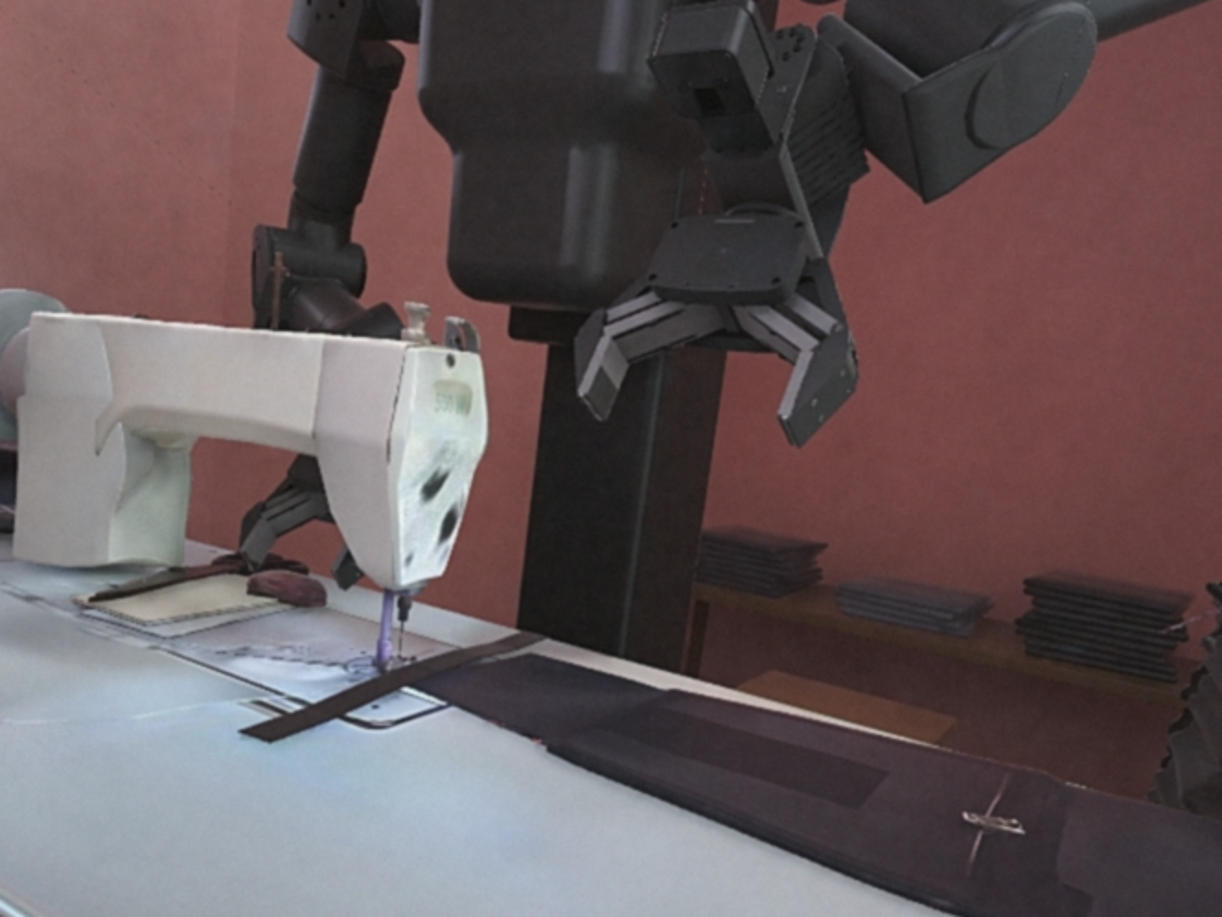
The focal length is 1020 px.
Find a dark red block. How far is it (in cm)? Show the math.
Pixel: (313, 590)
Edges: (249, 578), (327, 597)
Span in pixels = √((327 - 249)² + (597 - 578)²) = 80 px
Physical span ≈ 6.5 cm
Distance from the camera = focal length · physical span / span in pixels = 1020 · 6.5 / 80 = 82.9 cm
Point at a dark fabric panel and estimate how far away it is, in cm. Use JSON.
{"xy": [1002, 833], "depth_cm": 51.2}
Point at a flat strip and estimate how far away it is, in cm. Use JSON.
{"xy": [416, 671], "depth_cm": 67.3}
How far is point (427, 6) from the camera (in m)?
0.933
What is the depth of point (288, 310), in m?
1.156
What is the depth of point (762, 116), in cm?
48.7
